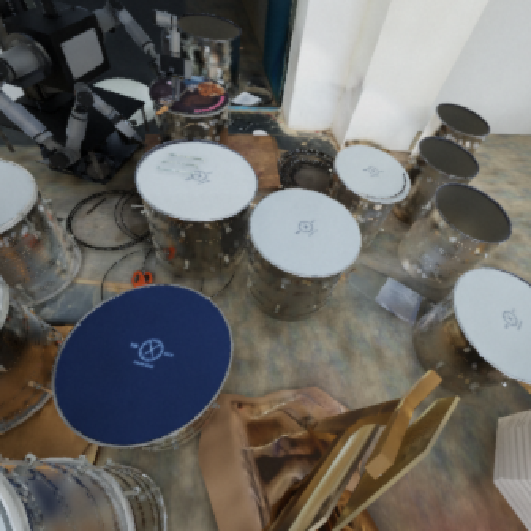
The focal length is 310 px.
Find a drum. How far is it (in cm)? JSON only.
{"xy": [135, 359], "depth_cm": 84.5}
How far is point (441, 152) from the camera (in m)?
2.05
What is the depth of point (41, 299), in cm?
131.4
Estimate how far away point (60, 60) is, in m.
1.25
